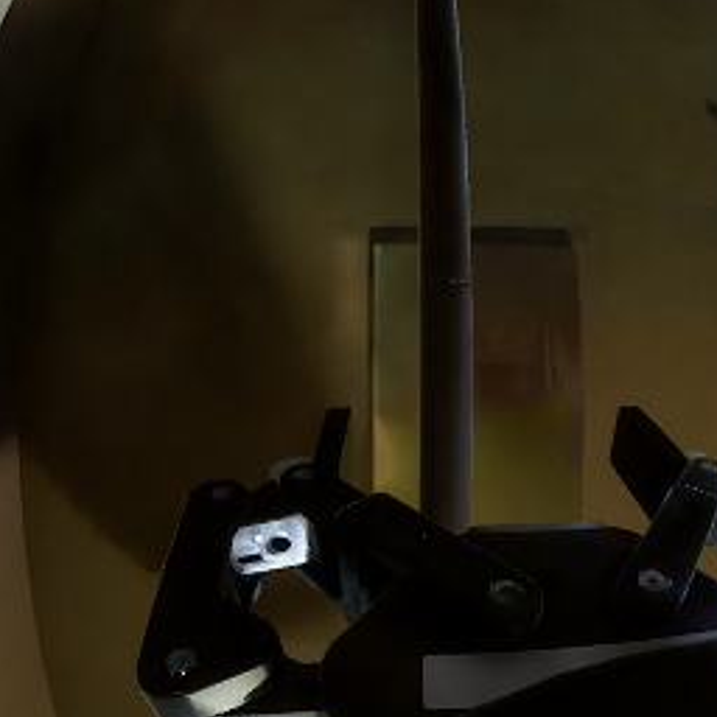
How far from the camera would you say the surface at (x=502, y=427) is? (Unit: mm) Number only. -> 473
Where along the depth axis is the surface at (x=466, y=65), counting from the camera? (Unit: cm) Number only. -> 55.4
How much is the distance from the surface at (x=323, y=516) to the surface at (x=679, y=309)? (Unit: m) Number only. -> 0.518
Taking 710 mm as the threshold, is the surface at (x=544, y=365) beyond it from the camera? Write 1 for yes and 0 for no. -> 0
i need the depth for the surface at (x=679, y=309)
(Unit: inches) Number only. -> 18.7
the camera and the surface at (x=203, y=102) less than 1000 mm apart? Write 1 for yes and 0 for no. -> 1
